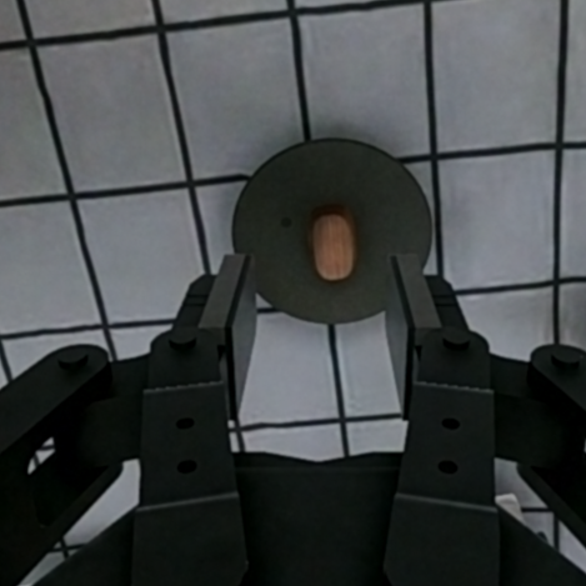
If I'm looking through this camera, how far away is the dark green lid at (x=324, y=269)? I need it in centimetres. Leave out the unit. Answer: 20.8
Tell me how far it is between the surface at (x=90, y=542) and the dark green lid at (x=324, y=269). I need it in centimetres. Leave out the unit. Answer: 12.5
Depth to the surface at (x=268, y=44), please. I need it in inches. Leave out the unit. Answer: 7.9
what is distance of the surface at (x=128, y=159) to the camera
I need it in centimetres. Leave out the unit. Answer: 21.8
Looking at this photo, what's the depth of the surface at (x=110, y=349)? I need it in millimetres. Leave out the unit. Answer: 249
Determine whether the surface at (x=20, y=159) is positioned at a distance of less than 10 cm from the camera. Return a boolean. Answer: False
